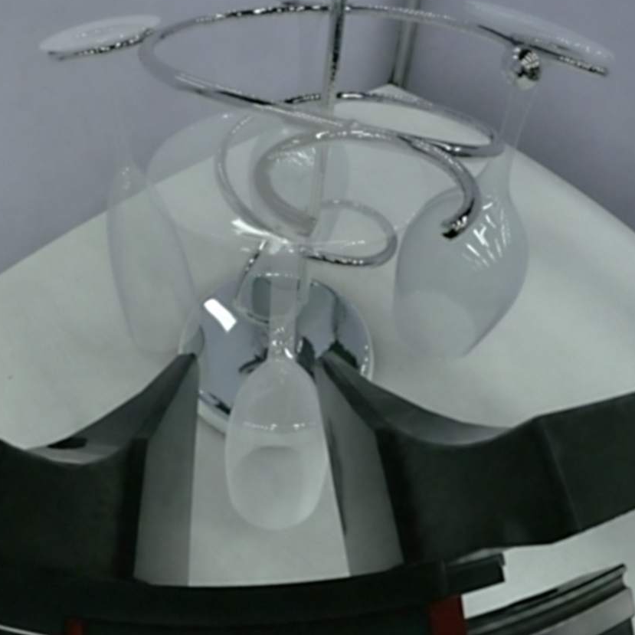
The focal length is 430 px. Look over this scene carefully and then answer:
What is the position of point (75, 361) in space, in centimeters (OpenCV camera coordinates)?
(-19.4, 3.7, 30.8)

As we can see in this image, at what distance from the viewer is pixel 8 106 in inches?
11.12

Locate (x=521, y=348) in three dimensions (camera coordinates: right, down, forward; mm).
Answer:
(186, 29, 362)

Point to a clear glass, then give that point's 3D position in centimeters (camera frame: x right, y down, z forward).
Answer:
(166, 313), at (-9.4, -0.2, 25.8)

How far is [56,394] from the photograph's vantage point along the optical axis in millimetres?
289

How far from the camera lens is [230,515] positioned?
0.26 meters

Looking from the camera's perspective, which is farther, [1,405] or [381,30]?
[381,30]

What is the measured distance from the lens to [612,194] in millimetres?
560

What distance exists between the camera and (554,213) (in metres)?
0.49

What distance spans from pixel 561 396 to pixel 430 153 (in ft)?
1.07

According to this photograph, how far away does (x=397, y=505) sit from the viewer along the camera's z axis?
73 mm

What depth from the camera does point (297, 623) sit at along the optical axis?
2.6cm

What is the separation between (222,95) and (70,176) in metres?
0.38

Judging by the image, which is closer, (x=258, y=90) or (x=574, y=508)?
(x=574, y=508)

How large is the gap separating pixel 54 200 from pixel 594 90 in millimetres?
734

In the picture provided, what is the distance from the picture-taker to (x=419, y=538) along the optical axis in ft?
0.22

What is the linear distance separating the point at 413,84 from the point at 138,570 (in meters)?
0.82

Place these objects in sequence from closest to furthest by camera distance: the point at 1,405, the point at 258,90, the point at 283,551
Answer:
the point at 283,551
the point at 1,405
the point at 258,90
